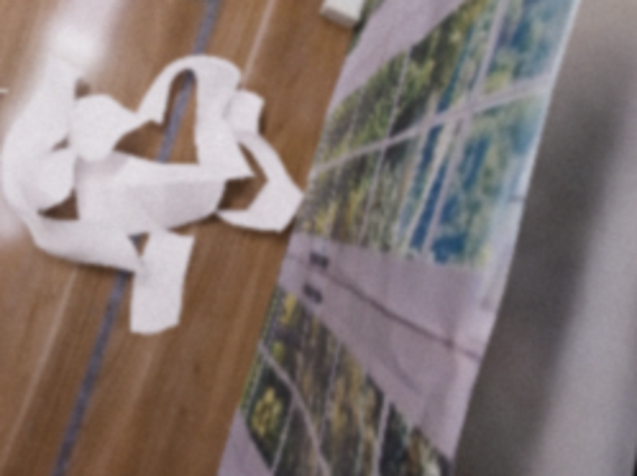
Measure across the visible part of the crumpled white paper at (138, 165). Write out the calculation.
True span ≈ 46.8 cm
Edges: (46, 251), (240, 72)
Span in pixels = sqrt((240 - 46)^2 + (251 - 72)^2) = 264 px
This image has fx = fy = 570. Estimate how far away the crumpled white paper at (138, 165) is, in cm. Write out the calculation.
Distance = focal length * true span / span in pixels = 570 * 46.8 / 264 = 101.0 cm
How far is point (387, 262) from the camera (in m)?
0.483
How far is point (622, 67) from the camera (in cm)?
161.4
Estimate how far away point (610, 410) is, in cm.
128.5
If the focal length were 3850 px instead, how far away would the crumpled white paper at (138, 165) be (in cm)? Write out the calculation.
Distance = focal length * true span / span in pixels = 3850 * 46.8 / 264 = 682.5 cm
